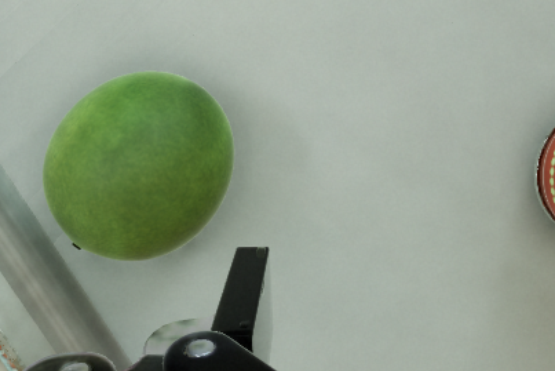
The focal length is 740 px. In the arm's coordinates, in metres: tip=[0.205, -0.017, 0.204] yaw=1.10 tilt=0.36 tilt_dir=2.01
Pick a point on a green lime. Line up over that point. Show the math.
Green lime: at (154, 200)
Where the gripper would land: (338, 207)
Error right in the image ≈ -0.068 m
Error up in the image ≈ 0.010 m
Image right, in the arm's axes = (cos(yaw), sin(yaw)) = (cos(1.10), sin(1.10)) = (0.454, 0.891)
Image up, in the arm's axes = (-sin(yaw), cos(yaw)) = (-0.891, 0.454)
Move = error right · image right + error up · image up = -0.068 · (0.454, 0.891) + 0.010 · (-0.891, 0.454) = (-0.040, -0.056) m
Target = tip + move = (0.205, -0.017) + (-0.040, -0.056) = (0.165, -0.073) m
Length of the move = √((-0.040)² + (-0.056)²) = 0.069 m
Lined up already (within 0.02 m)? 0.069 ≥ 0.02, so no
